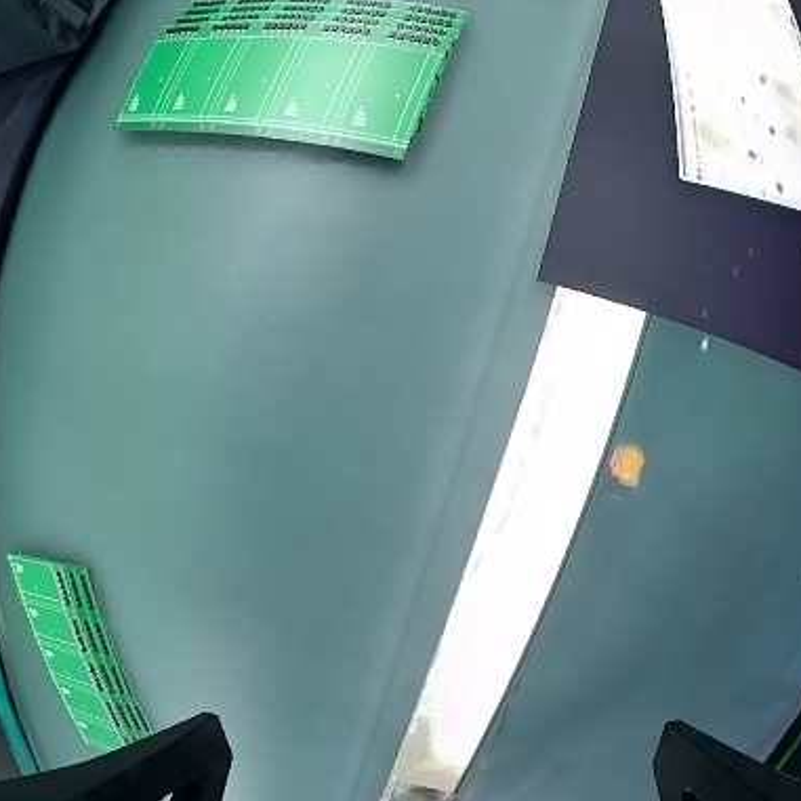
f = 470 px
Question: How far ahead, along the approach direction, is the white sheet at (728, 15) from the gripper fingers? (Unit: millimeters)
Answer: ~153mm

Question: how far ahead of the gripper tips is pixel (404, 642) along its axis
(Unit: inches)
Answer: ~6in

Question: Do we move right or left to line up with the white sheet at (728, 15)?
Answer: Right

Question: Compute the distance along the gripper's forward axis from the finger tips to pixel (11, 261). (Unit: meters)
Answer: ~0.17m

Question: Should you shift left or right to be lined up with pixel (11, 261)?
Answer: Left

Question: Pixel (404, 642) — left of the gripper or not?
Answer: Yes

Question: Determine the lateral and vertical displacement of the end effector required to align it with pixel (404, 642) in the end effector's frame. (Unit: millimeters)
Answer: Left: 28mm, down: 86mm

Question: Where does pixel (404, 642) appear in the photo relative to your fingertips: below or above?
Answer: Above

